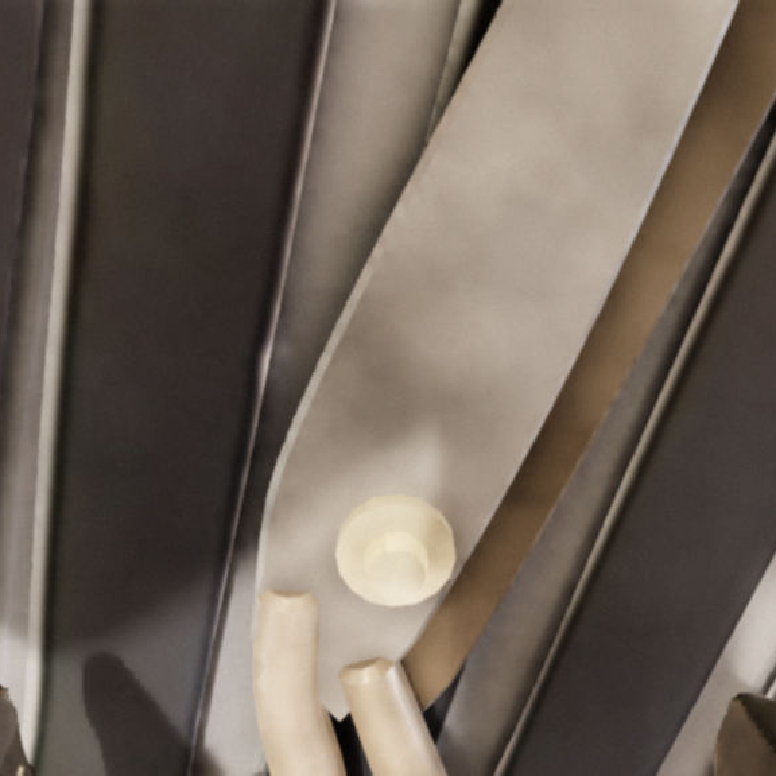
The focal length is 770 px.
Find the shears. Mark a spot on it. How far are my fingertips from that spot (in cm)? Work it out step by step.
Where the fingertips would meet: pixel (369, 722), depth ≈ 9.6 cm
Shears: pixel (516, 400), depth ≈ 9.0 cm
Forward = object depth - fingertip depth = 9.0 - 9.6 = -0.6 cm
Right of the fingertips ≈ 1.7 cm
Down from the fingertips ≈ -4.1 cm
Total distance = sqrt(forward^2 + right^2 + down^2) = sqrt((-0.6)^2 + 1.7^2 + (-4.1)^2) = 4.5 cm
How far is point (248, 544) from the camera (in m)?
0.112
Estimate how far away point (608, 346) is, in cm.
9.1
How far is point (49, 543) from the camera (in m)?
0.109
